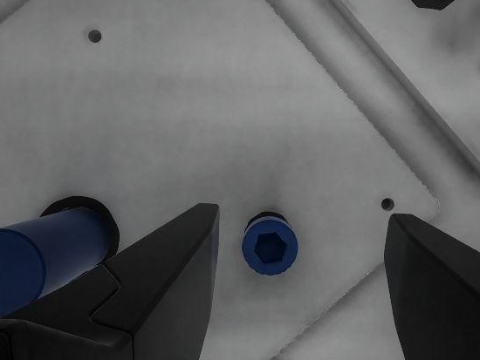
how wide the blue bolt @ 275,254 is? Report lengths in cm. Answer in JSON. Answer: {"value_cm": 1.3}
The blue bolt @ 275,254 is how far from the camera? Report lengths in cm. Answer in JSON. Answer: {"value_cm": 13.2}
